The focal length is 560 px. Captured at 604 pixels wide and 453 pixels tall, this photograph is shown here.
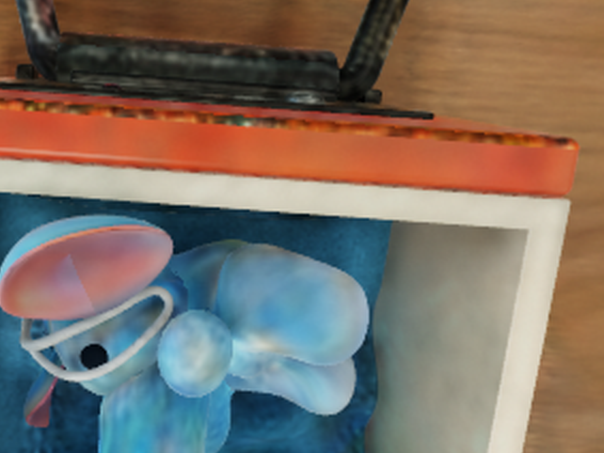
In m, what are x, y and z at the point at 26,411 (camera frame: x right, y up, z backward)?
(-0.066, -0.044, -0.126)

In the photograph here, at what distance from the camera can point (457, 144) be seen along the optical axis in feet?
0.322

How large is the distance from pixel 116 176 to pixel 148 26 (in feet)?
0.292

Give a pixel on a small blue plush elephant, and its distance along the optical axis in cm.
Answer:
[154, 317], 10.3 cm

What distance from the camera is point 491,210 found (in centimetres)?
10.3

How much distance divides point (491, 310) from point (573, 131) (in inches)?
4.30

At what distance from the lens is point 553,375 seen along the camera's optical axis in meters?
0.225

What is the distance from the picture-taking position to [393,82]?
181 mm

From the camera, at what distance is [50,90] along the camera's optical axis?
9.4 centimetres

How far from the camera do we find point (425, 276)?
0.136 meters

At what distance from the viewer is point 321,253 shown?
14.7 cm

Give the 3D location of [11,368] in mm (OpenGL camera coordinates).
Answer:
(-72, -35, -129)

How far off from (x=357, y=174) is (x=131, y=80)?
2.04 inches

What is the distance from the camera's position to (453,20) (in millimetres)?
181

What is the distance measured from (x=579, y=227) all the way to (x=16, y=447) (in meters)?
0.180
